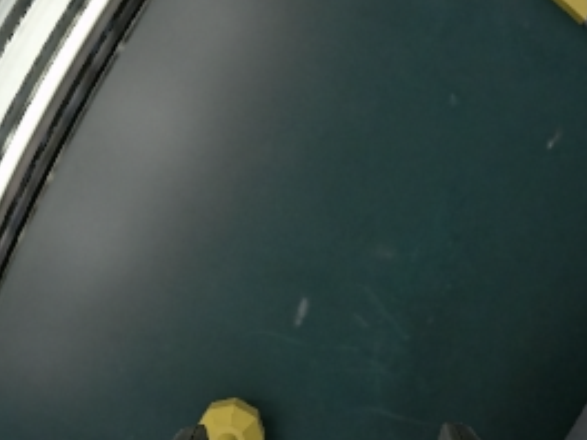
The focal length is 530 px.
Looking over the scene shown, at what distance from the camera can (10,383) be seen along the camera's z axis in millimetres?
220

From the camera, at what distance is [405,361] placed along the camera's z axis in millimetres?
223

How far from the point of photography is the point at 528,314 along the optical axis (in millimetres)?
224

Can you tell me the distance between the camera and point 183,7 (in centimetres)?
22.7

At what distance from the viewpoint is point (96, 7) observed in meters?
0.229

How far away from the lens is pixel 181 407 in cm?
22.1

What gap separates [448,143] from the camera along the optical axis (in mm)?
226

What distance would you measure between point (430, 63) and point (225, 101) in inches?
3.70

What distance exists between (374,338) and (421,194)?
6.6 centimetres

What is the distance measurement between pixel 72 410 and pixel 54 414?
0.010m

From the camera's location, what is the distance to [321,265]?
224 millimetres

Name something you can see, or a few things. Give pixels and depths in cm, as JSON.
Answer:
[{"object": "finial", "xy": [223, 425], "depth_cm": 19.3}]

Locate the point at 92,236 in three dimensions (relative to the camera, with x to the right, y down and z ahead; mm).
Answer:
(-89, 8, 223)

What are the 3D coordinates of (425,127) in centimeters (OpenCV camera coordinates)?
(5.9, -4.0, 22.7)

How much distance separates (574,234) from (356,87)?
124 mm
